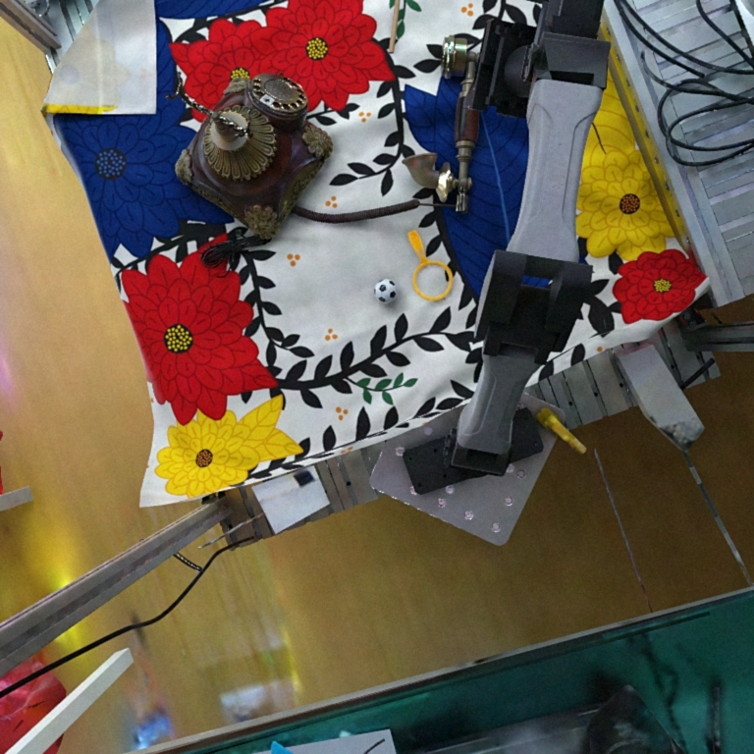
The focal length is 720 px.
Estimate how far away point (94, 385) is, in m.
1.913
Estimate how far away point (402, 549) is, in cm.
186.1
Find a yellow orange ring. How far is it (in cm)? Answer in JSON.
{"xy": [415, 243], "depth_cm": 109.2}
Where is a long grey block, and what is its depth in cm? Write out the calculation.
Position in the image: (676, 424)
Edges: (629, 349), (690, 447)
Apparent size = sqrt((690 - 629)^2 + (447 - 349)^2) = 115 px
Actual size: about 17.0 cm
Distance = focal length * actual size / apparent size = 720 * 17.0 / 115 = 106.4 cm
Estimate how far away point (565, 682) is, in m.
1.098
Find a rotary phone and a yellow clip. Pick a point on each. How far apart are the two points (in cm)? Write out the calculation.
Rotary phone: pixel (257, 165), depth: about 100.2 cm
Yellow clip: pixel (548, 414), depth: about 106.2 cm
Offset in the image plane: about 54.5 cm
Depth offset = 106.2 - 100.2 = 6.0 cm
Total distance = sqrt(offset in the image plane^2 + depth offset^2) = sqrt(54.5^2 + 6.0^2) = 54.8 cm
